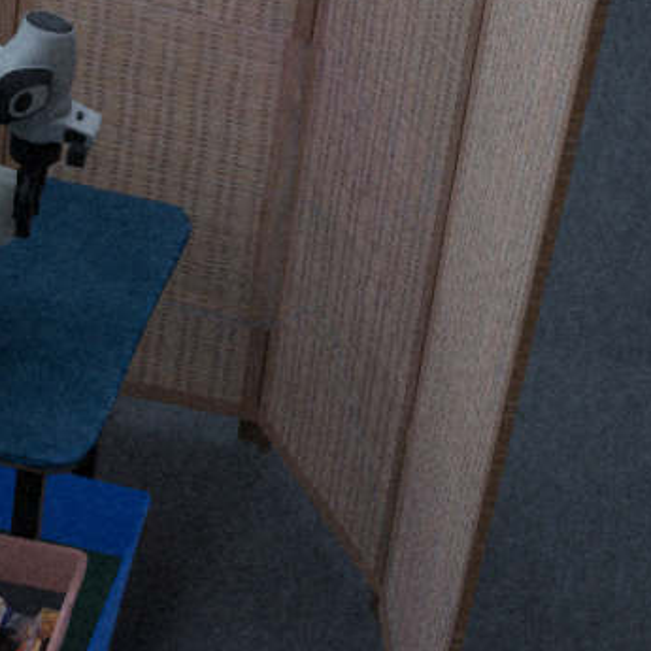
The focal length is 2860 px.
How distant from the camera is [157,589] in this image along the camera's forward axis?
486.5cm

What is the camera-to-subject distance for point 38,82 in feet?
12.82

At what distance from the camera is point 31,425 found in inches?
159.41

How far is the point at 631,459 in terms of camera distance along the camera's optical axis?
17.574ft

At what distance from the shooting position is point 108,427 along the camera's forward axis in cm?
521.0

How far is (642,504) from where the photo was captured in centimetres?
525.0

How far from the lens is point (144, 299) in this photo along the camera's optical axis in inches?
170.85

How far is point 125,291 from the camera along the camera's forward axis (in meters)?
4.35

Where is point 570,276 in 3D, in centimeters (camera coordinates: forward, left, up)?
(582.9, -49.8, 9.9)

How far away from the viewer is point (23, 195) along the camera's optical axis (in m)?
4.03

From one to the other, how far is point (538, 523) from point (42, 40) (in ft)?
5.40

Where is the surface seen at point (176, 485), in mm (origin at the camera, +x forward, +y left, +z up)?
(5100, 267, -287)

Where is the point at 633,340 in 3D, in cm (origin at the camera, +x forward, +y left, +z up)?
(567.4, -60.8, -3.0)
